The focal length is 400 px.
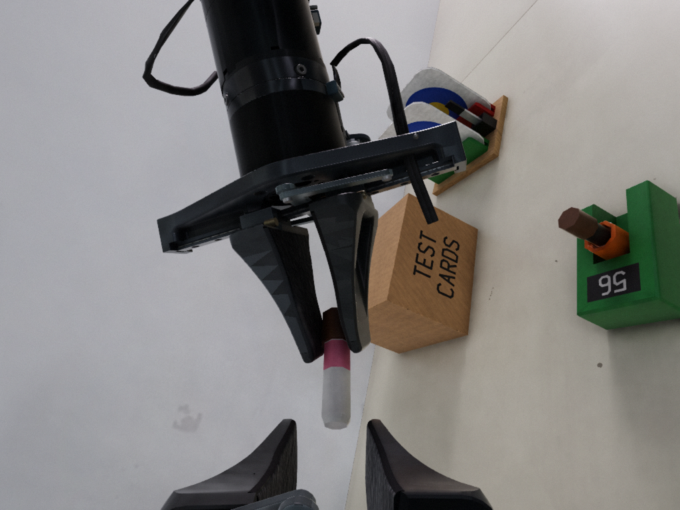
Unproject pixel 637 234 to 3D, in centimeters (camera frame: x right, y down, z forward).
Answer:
(19.8, -1.3, 27.0)

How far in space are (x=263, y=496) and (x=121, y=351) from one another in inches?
18.14

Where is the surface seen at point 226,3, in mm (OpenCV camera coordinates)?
(-55, -121, 195)

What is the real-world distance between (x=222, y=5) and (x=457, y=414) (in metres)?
0.389

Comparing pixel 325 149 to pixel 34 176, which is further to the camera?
pixel 34 176

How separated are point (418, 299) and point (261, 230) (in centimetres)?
27.4

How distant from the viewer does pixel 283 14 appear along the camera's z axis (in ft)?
0.640

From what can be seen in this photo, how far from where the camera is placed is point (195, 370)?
0.510 m

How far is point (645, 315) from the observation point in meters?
0.262

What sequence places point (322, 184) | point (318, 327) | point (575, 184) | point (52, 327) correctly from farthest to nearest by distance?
point (52, 327), point (575, 184), point (318, 327), point (322, 184)

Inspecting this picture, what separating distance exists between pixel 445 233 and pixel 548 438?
240 millimetres

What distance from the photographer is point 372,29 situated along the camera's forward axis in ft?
3.149

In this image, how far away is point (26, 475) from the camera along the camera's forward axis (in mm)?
406

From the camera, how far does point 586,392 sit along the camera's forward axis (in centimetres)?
29.2

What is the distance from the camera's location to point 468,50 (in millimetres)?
790

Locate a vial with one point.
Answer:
(333, 401)

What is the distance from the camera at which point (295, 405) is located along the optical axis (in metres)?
0.546

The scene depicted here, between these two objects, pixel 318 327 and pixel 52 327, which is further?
pixel 52 327
